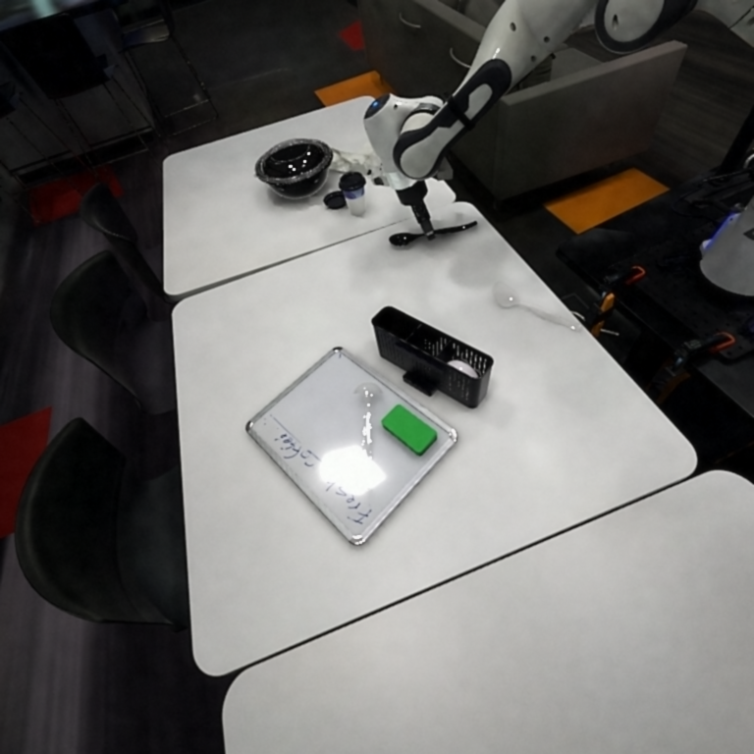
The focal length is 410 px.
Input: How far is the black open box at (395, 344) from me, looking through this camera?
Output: 0.818 m
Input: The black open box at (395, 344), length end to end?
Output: 0.261 m
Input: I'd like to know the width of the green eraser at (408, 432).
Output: 0.056 m
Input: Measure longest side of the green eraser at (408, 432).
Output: 0.105 m
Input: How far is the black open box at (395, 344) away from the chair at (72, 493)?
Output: 0.751 m
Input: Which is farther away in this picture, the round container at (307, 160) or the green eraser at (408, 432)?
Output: The round container
